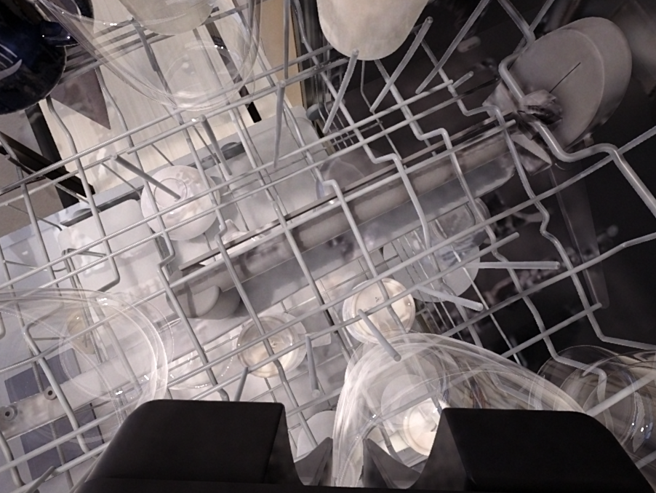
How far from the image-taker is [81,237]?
550 mm

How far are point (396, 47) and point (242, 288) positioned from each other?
187mm

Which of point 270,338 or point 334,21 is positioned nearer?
point 334,21

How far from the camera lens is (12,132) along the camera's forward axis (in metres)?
0.905

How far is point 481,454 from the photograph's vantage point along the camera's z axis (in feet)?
0.143

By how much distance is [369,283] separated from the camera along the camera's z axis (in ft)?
0.756

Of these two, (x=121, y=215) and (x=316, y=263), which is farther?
(x=121, y=215)

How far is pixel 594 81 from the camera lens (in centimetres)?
18.8

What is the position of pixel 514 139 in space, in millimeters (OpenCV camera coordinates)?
(122, -70, 250)

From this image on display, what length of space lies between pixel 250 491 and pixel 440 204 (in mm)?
292

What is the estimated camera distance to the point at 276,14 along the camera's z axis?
553 millimetres

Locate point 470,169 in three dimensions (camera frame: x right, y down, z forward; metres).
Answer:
(0.096, -0.052, 0.257)

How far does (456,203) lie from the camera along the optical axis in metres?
0.308

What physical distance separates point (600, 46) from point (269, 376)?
385 millimetres

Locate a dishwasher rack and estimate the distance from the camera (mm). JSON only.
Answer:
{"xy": [553, 77], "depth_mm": 210}

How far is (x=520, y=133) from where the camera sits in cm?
24.5

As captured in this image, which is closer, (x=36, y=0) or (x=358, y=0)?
(x=358, y=0)

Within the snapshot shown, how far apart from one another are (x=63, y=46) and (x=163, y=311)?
349mm
